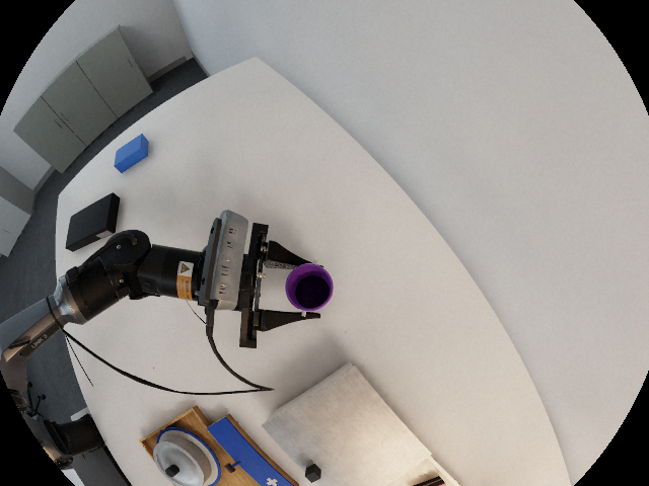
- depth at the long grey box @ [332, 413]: 23.8 centimeters
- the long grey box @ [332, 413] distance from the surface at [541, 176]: 34.3 centimeters
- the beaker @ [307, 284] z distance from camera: 30.4 centimeters
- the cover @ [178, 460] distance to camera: 19.9 centimeters
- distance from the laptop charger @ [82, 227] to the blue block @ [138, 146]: 23.2 centimeters
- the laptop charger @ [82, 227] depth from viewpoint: 34.8 centimeters
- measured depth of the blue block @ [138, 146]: 40.8 centimeters
